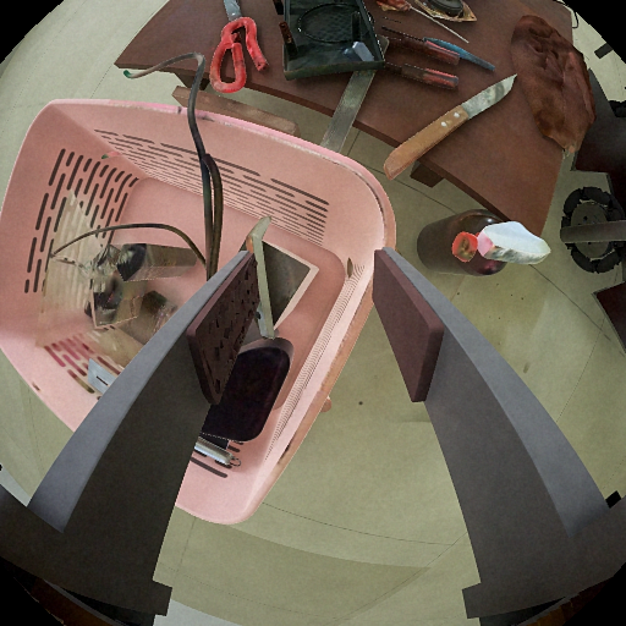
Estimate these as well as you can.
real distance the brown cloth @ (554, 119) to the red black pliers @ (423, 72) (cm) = 18
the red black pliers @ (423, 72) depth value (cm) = 18
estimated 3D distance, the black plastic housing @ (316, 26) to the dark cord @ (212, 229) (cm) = 27
